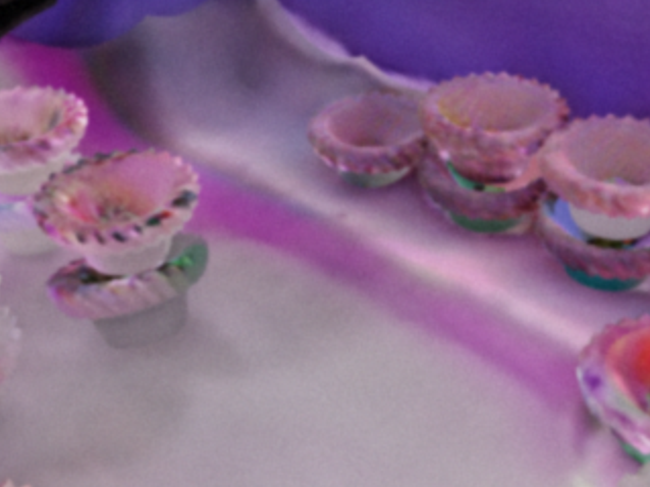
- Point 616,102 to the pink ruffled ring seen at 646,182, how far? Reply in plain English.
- roughly 5.2 cm
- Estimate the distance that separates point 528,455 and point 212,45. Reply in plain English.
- Around 31.4 cm, point to point.
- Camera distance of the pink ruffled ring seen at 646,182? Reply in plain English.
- That's 38.1 cm.
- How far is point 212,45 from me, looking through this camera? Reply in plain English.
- About 55.1 cm.
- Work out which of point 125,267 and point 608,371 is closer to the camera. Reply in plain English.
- Point 608,371, I think.
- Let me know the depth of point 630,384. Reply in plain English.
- The camera is 32.8 cm from point 630,384.
